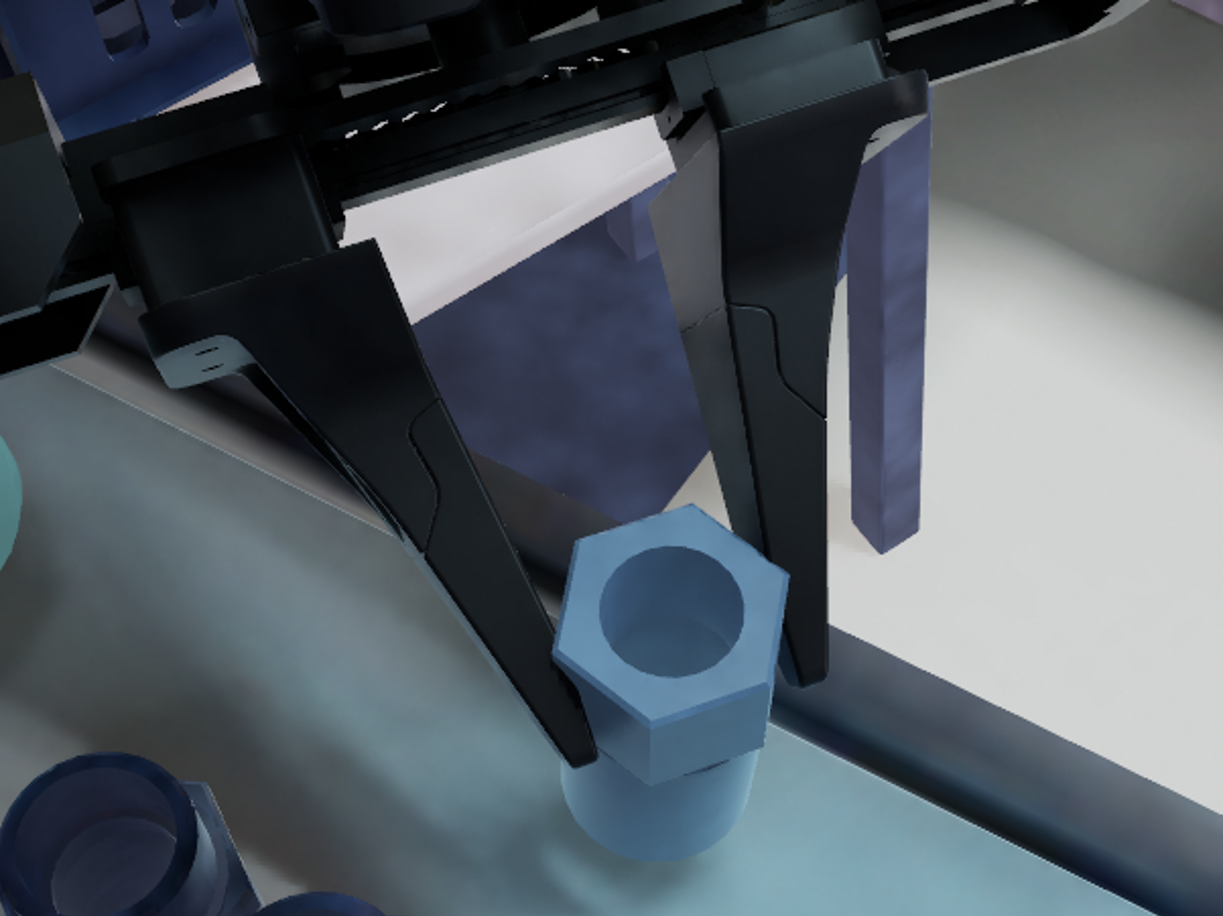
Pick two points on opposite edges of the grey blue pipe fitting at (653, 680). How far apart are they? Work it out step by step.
True size ≈ 2.8 cm
Opposite edges: (557, 665), (771, 699)
Size in the image = √((771 − 557)² + (699 − 665)²) = 217 px
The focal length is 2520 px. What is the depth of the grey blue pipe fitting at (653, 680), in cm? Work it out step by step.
Distance = focal length × true size ÷ size in the image = 2520 × 2.8 ÷ 217 = 32.5 cm
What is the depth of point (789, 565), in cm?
32.5
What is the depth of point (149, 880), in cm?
37.0
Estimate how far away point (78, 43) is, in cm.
54.4
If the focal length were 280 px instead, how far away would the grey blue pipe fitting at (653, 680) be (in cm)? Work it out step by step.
Distance = focal length × true size ÷ size in the image = 280 × 2.8 ÷ 217 = 3.6 cm
